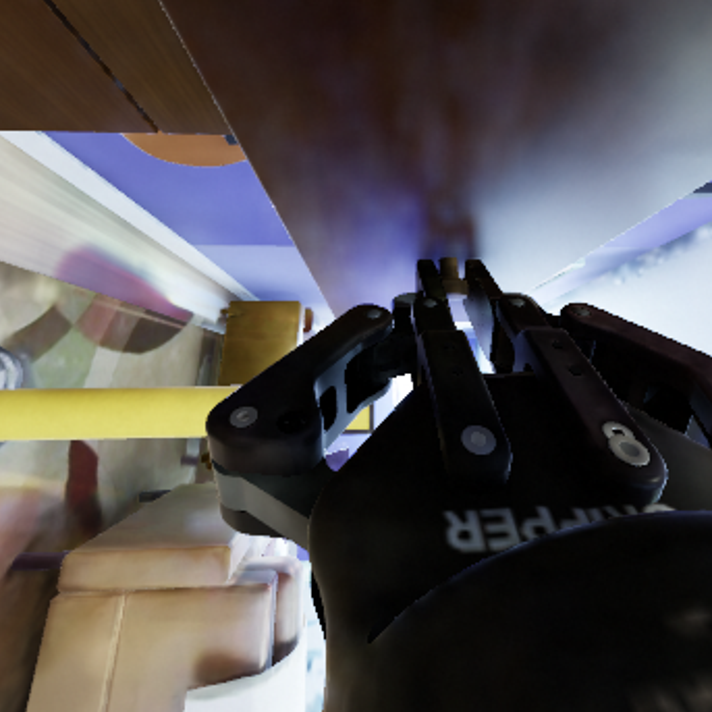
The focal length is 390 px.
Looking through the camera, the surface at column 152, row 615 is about 137 centimeters away.
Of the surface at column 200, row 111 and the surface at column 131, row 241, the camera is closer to the surface at column 200, row 111.
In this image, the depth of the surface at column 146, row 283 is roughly 179 centimeters.
